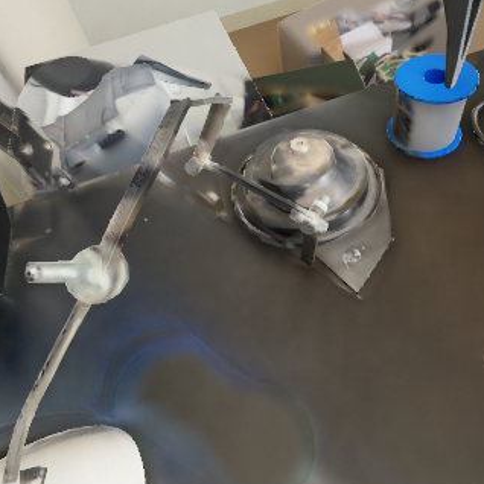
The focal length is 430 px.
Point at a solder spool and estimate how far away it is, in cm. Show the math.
Pixel: (439, 108)
Edges: (396, 96), (460, 114)
Span in the image = sqrt((460 - 396)**2 + (114 - 96)**2) = 66 px
Actual span ~ 4.6 cm
Depth = focal length * actual span / span in the image = 430 * 4.6 / 66 = 30.0 cm
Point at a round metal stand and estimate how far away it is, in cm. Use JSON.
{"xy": [303, 210], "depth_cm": 21.9}
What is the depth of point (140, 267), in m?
0.302
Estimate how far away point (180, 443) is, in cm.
23.0
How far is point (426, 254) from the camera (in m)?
0.278
